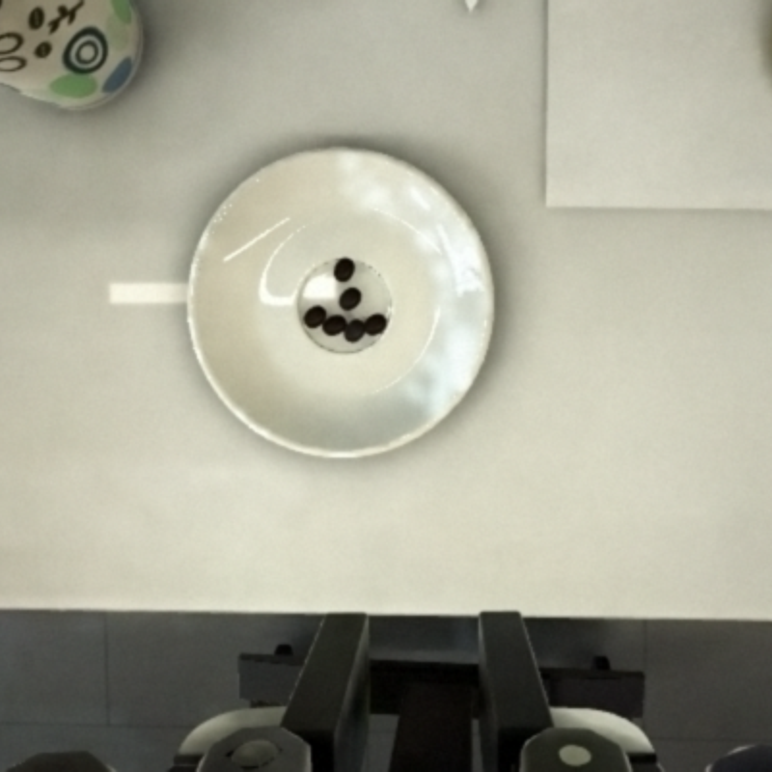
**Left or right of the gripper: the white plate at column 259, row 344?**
I'm going with left.

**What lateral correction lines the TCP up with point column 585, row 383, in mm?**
From here, 63 mm right.

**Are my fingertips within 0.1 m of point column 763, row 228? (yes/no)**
no

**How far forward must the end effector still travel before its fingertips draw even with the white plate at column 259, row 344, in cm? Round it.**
About 17 cm.

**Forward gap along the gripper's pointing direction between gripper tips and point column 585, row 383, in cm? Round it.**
Approximately 17 cm.

